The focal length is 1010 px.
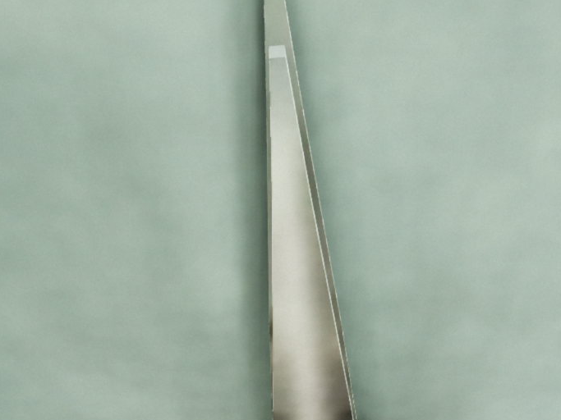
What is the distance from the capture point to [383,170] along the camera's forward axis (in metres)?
0.074

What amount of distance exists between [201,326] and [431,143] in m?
0.027

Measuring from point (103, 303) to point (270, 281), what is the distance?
0.58 inches

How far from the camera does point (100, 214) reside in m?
0.076

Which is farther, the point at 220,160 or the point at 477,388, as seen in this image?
the point at 477,388

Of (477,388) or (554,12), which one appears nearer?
(554,12)

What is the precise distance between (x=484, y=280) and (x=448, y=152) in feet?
0.051

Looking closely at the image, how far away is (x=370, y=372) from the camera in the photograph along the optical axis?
93 millimetres

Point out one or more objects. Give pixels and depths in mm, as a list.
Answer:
- metal tweezers [314,373]: 75 mm

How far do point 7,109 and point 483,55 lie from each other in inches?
1.26

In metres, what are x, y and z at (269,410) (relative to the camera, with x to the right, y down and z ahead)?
(-0.001, 0.019, 0.097)

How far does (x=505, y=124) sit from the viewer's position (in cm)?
7.1

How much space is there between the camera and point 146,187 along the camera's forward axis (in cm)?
7.4

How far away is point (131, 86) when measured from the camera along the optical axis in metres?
0.067

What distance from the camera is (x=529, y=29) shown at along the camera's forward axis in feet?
0.214

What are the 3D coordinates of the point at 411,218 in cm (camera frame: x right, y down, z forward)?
(1.0, 0.1, 7.8)

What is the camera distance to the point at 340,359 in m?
0.074
